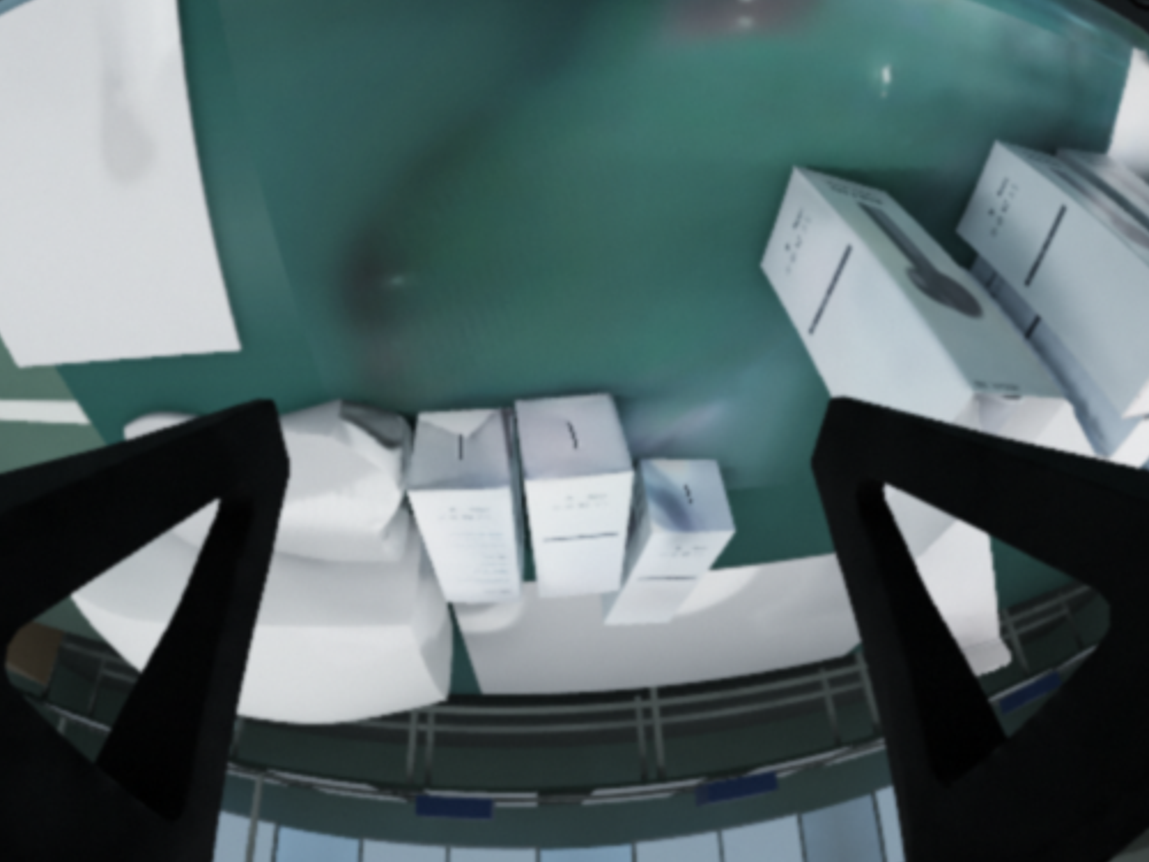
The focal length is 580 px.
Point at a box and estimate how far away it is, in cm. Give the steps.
Pixel: (596, 476)
Edges: (526, 500), (631, 488)
Apparent span = √((631 − 526)² + (500 − 488)²) = 106 px
Physical span ≈ 6.9 cm
Depth = focal length × physical span / apparent span = 580 × 6.9 / 106 = 37.8 cm
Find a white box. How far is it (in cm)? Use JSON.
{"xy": [1030, 231], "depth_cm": 23.6}
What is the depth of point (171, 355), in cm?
38.2
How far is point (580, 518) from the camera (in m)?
0.385
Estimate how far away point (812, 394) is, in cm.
40.7
